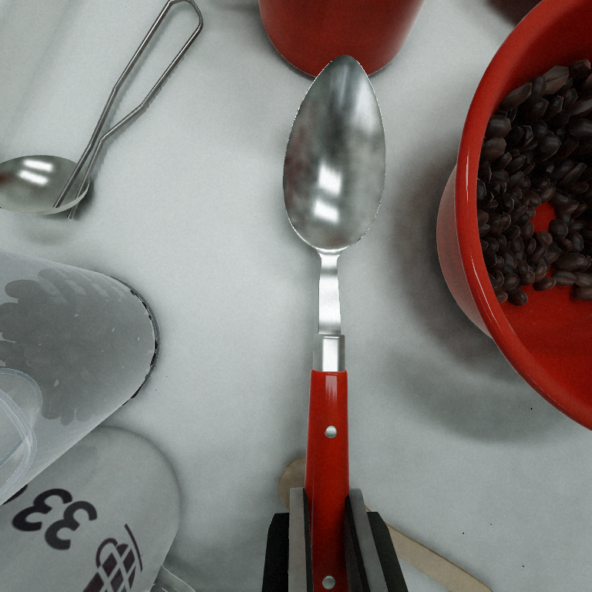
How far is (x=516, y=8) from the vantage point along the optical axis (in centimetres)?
13.5

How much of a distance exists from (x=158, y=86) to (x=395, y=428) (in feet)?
0.692

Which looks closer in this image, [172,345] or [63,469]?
[63,469]

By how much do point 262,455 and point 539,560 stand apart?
0.522 feet

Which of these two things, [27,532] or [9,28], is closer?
[27,532]

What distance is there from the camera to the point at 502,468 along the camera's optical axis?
13.3cm

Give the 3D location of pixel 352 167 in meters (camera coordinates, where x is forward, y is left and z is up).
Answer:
(0.100, -0.023, 0.052)

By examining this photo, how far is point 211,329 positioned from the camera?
0.126 meters

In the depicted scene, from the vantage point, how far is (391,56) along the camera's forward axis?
0.124 metres

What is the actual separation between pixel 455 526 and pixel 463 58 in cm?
24.9

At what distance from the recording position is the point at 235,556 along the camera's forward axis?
0.126 m

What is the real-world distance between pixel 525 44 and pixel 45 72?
20.1cm

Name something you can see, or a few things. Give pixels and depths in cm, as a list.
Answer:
- small steel utensil (47, 179): 12.2 cm
- dark beans (531, 244): 12.4 cm
- spoon (335, 171): 10.2 cm

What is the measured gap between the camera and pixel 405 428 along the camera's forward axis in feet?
0.428

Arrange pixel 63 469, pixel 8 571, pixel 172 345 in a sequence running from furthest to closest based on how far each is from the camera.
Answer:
1. pixel 172 345
2. pixel 63 469
3. pixel 8 571

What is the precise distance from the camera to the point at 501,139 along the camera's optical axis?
0.335 feet

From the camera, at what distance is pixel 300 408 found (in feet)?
0.420

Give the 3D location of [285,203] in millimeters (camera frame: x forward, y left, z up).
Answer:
(97, 4, 36)
